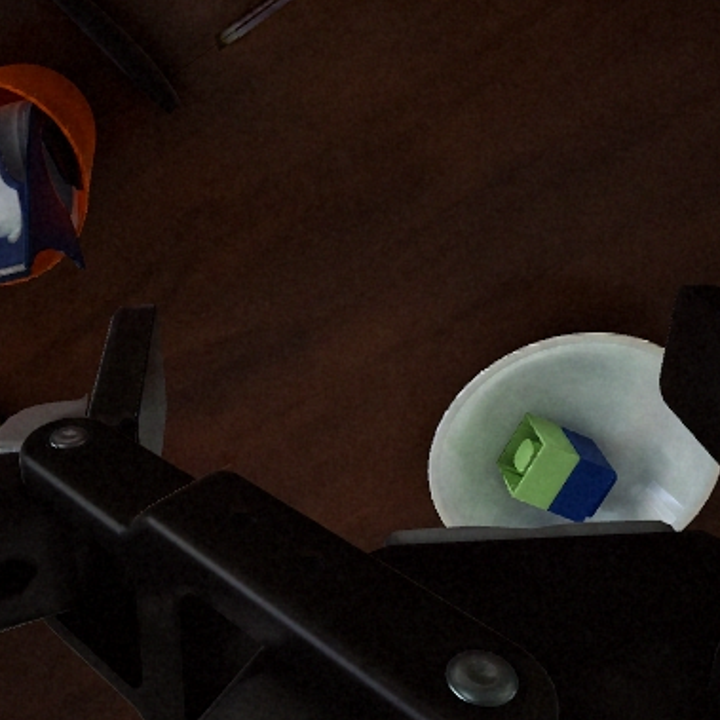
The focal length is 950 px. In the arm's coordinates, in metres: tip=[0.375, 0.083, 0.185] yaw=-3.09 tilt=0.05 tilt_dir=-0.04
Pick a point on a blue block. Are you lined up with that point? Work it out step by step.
Blue block: at (589, 483)
Where the gripper would land: (325, 53)
Offset right in the image ~ 0.123 m
Offset up in the image ~ -0.196 m
Image right, in the arm's axes = (cos(yaw), sin(yaw)) = (cos(-3.09), sin(-3.09)) = (-0.999, -0.052)
Image up, in the arm's axes = (-sin(yaw), cos(yaw)) = (0.052, -0.999)
Move = offset right * image right + offset up * image up = 0.123 * (-0.999, -0.052) + (-0.196) * (0.052, -0.999) = (-0.133, 0.189) m
New position = tip + move = (0.375, 0.083) + (-0.133, 0.189) = (0.242, 0.272) m
Distance to move = sqrt((-0.133)**2 + 0.189**2) = 0.231 m
Lined up (within 0.02 m)? 0.231 >= 0.02, so no
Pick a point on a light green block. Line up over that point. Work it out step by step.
Light green block: at (538, 464)
Where the gripper would land: (325, 53)
Offset right in the image ~ 0.098 m
Offset up in the image ~ -0.184 m
Image right, in the arm's axes = (cos(yaw), sin(yaw)) = (cos(-3.09), sin(-3.09)) = (-0.999, -0.052)
Image up, in the arm's axes = (-sin(yaw), cos(yaw)) = (0.052, -0.999)
Move = offset right * image right + offset up * image up = 0.098 * (-0.999, -0.052) + (-0.184) * (0.052, -0.999) = (-0.107, 0.179) m
New position = tip + move = (0.375, 0.083) + (-0.107, 0.179) = (0.268, 0.262) m
Distance to move = sqrt((-0.107)**2 + 0.179**2) = 0.209 m
Lined up before the move (within 0.02 m)? 0.209 >= 0.02, so no
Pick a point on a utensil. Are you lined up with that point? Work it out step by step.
Utensil: at (170, 101)
Where the gripper would land: (325, 53)
Offset right in the image ~ -0.065 m
Offset up in the image ~ -0.014 m
Image right, in the arm's axes = (cos(yaw), sin(yaw)) = (cos(-3.09), sin(-3.09)) = (-0.999, -0.052)
Image up, in the arm's axes = (-sin(yaw), cos(yaw)) = (0.052, -0.999)
Move = offset right * image right + offset up * image up = -0.065 * (-0.999, -0.052) + (-0.014) * (0.052, -0.999) = (0.064, 0.017) m
New position = tip + move = (0.375, 0.083) + (0.064, 0.017) = (0.439, 0.100) m
Distance to move = sqrt(0.064**2 + 0.017**2) = 0.066 m
Lined up (within 0.02 m)? 0.066 >= 0.02, so no
